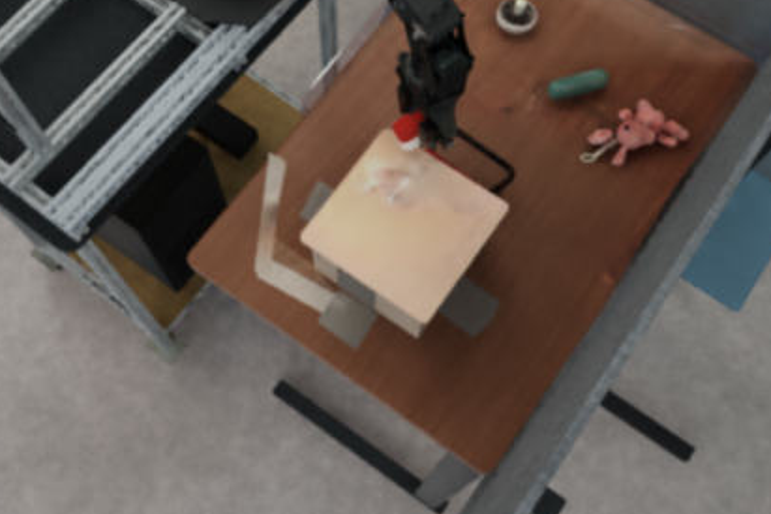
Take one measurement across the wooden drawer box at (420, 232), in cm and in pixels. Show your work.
Actual size ≈ 19.2 cm
Edges: (307, 246), (498, 224)
Apparent size = √((498 - 307)² + (246 - 224)²) = 192 px
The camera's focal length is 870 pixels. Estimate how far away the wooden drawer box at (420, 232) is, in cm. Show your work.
Depth = focal length · actual size / apparent size = 870 · 19.2 / 192 = 87.0 cm
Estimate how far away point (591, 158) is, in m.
1.011
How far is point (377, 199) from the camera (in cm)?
87.8
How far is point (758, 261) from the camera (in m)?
1.185
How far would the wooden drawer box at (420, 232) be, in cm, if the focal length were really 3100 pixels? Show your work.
Depth = focal length · actual size / apparent size = 3100 · 19.2 / 192 = 310.0 cm
